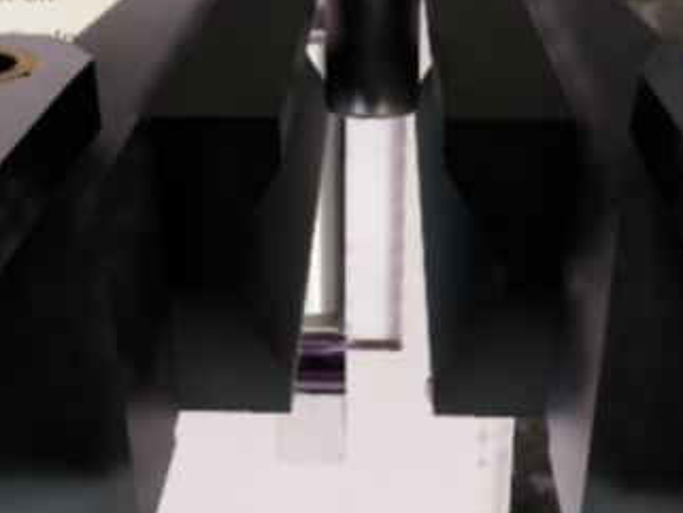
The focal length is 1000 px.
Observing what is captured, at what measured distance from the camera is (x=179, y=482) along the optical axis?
0.536 feet

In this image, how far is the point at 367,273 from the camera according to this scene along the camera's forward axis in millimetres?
152

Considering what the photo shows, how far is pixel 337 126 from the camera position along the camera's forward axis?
14.8 centimetres

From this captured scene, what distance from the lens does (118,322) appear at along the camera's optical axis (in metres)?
0.052

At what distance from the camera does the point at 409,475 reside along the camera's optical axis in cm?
16.1

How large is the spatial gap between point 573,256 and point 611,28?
0.77 inches

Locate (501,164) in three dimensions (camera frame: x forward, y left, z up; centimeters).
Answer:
(5.8, -0.9, 0.5)

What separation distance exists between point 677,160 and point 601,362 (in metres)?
0.013

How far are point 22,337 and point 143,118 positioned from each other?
1.4cm

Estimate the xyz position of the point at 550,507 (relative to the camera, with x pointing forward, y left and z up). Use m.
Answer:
(0.204, -0.042, -0.050)

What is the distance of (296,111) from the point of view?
3.79 inches

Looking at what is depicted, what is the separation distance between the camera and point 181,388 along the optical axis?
6.8 centimetres

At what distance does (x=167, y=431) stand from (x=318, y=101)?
50 millimetres

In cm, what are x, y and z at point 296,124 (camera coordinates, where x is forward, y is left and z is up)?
(9.4, 0.4, 1.3)

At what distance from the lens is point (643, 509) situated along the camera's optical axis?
0.054m

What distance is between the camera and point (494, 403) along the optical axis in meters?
0.067
